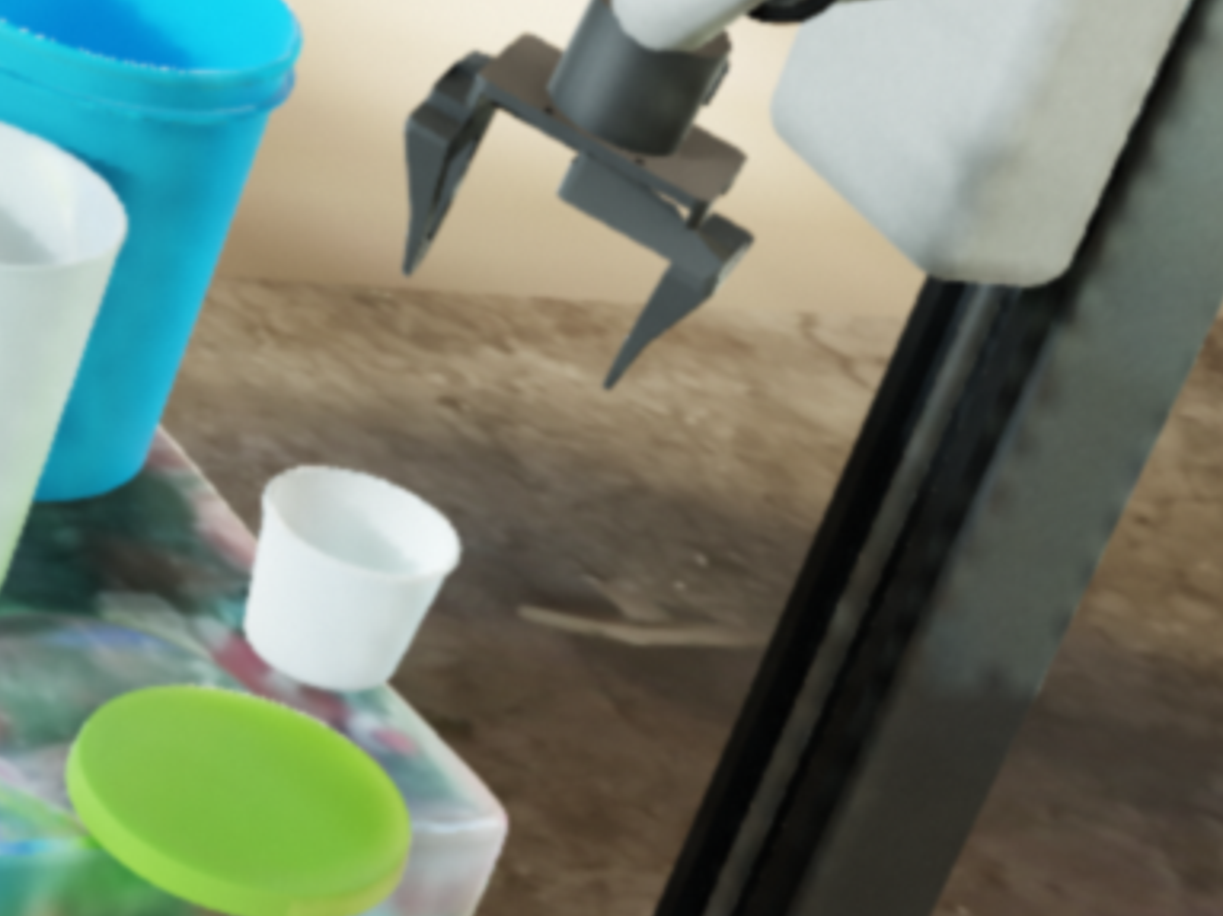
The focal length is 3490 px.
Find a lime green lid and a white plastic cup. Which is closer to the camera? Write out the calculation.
Lime green lid: pixel (266, 786), depth ≈ 135.2 cm
White plastic cup: pixel (336, 525), depth ≈ 149.0 cm
Comparison: 135.2 < 149.0
Closer: lime green lid
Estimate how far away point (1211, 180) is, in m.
1.72
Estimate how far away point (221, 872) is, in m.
1.29
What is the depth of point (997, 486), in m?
1.78
